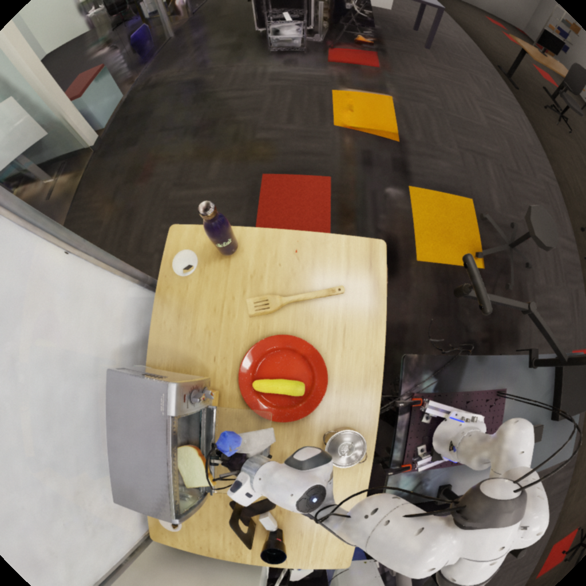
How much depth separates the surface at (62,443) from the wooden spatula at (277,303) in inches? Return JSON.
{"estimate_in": 15.4}
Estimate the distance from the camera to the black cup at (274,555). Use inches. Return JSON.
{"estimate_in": 21.8}
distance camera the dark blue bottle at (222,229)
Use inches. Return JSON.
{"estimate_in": 26.9}
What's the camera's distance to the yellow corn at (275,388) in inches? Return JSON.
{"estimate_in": 28.4}
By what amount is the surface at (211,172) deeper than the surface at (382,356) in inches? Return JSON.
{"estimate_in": 43.0}
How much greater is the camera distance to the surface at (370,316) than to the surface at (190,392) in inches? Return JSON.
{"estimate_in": 9.1}
